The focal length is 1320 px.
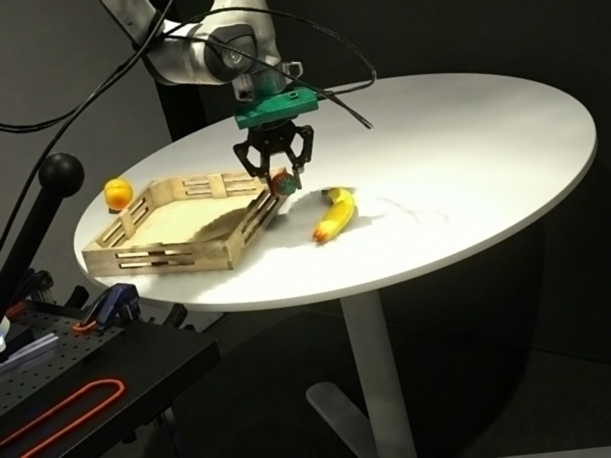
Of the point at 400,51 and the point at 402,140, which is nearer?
the point at 402,140

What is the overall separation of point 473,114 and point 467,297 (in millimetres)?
766

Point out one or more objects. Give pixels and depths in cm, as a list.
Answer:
- red strawberry (280, 186): 222.7 cm
- yellow banana (336, 211): 224.0 cm
- round yellow-orange fruit (121, 192): 254.6 cm
- wooden crate (223, 225): 237.8 cm

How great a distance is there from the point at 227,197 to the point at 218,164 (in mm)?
206

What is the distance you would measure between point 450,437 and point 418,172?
0.794 m

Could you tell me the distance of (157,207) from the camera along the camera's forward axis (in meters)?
2.530

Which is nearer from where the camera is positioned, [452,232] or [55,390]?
[55,390]

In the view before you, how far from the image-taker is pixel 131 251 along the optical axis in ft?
7.415

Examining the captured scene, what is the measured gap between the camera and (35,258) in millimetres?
3183

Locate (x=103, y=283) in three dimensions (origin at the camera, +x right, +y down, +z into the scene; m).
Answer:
(-0.351, 0.094, 2.284)

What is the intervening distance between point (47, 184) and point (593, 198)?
1.868 meters

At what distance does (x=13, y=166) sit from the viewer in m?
3.108

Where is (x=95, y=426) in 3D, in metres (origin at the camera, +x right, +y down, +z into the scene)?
(-0.269, 0.252, 1.682)

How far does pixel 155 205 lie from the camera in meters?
2.527

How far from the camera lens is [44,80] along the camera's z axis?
3154 millimetres

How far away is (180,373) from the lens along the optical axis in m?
1.781

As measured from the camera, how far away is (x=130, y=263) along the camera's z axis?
2.320 m

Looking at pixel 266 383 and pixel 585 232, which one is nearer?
pixel 585 232
